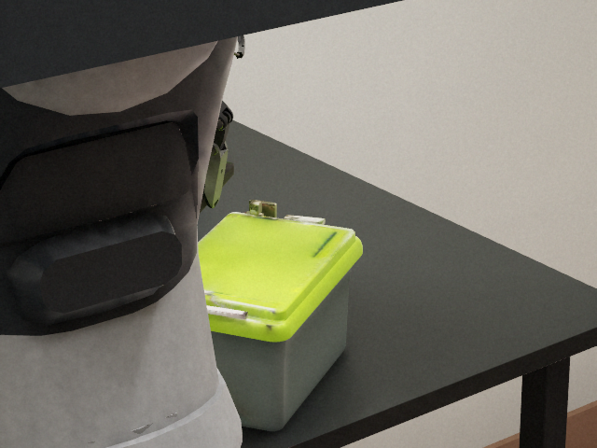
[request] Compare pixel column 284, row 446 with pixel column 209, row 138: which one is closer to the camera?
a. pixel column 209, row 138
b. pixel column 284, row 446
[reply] a. pixel column 209, row 138
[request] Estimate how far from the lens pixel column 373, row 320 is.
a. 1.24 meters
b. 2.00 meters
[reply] b. 2.00 meters
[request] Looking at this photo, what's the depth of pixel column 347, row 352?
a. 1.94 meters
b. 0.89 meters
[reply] a. 1.94 meters
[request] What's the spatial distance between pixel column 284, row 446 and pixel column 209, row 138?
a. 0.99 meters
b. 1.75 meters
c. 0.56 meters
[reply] c. 0.56 meters
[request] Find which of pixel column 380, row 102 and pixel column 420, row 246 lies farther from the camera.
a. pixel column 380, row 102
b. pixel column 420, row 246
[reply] a. pixel column 380, row 102
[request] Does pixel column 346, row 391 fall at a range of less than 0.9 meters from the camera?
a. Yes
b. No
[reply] b. No
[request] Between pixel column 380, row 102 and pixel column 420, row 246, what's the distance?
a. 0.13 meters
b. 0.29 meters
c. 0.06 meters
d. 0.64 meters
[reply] d. 0.64 meters
